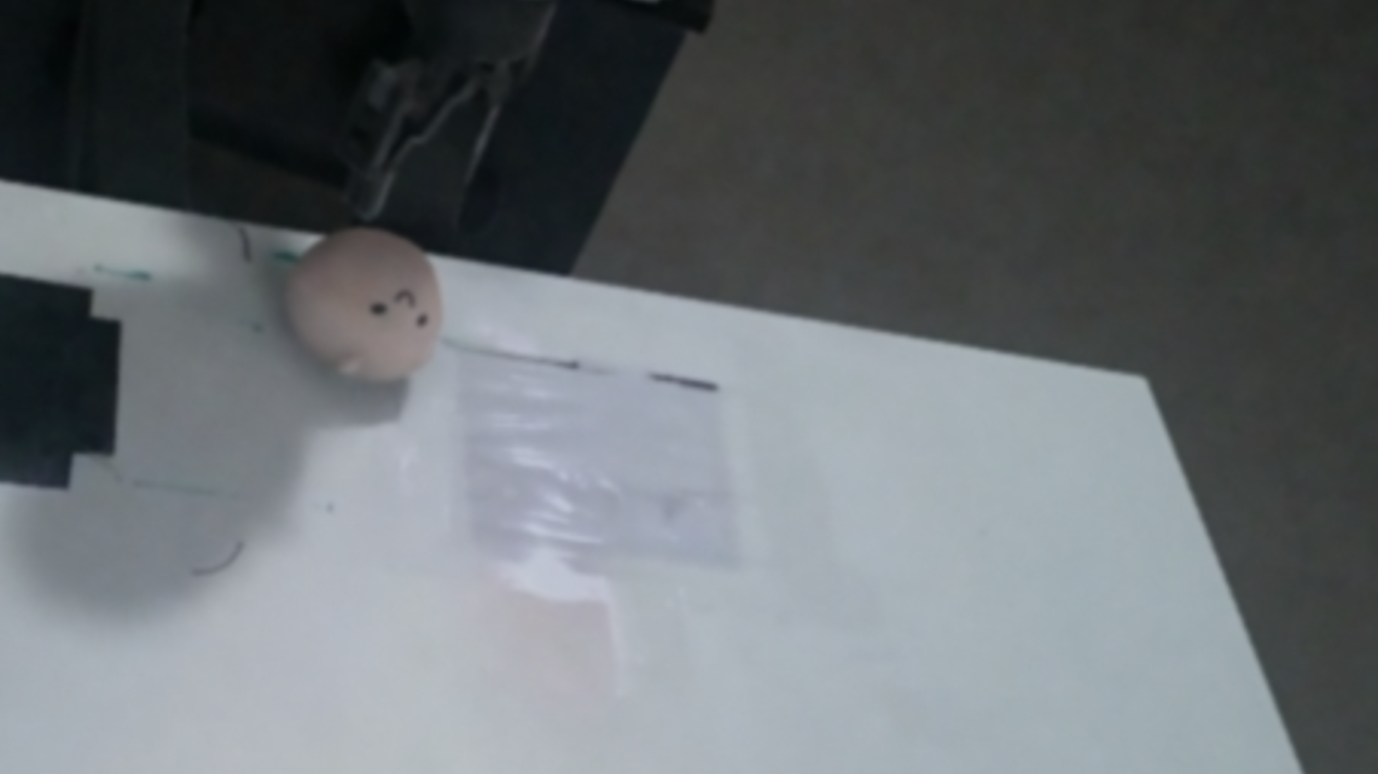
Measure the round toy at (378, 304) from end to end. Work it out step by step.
Actual size ≈ 9.1 cm
Edge pixels: (286, 304), (442, 304)
Size in the image = 442 - 286 = 156 px
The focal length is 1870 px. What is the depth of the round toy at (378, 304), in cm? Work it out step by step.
Distance = focal length · actual size / size in the image = 1870 · 9.1 / 156 = 109.1 cm
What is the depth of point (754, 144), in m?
2.686
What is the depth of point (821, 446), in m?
1.219
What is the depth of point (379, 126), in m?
0.939
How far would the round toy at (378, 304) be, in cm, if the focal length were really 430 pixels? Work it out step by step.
Distance = focal length · actual size / size in the image = 430 · 9.1 / 156 = 25.1 cm
